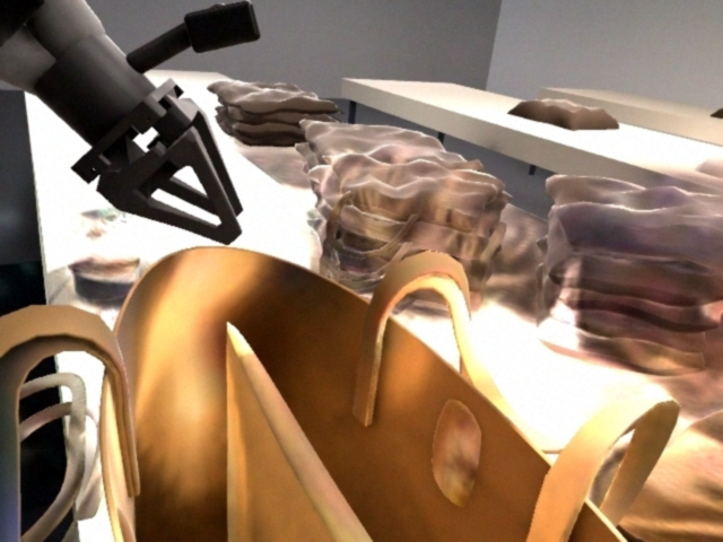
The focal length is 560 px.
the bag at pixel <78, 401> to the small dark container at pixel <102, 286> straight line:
0.30 m
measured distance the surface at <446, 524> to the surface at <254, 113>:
1.78 m
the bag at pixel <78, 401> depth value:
0.63 m
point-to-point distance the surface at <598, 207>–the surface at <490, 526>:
0.67 m
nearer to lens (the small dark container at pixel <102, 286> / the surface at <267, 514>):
the surface at <267, 514>
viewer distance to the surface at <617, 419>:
0.22 m
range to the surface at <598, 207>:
0.84 m
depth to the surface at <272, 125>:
1.96 m
